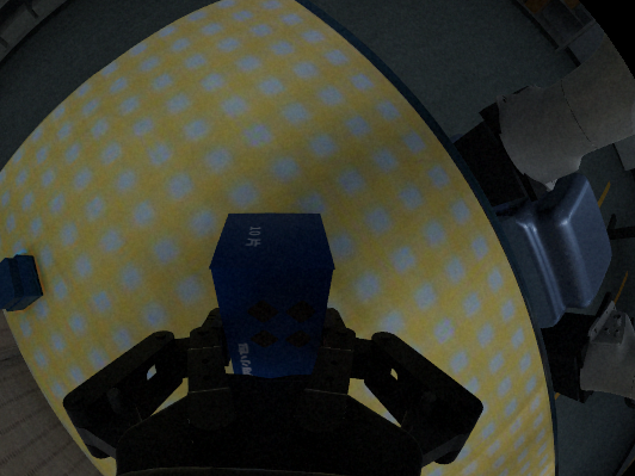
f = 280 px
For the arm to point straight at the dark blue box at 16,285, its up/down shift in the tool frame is 0.8 in down.
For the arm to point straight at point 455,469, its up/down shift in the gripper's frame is 12.9 in down.
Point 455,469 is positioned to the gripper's right.
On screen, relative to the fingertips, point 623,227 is higher.
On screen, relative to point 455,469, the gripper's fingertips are higher.
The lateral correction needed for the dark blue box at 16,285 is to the left.
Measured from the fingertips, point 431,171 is 11.7 in away.
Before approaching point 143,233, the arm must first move 6.4 in left and 1.1 in up.
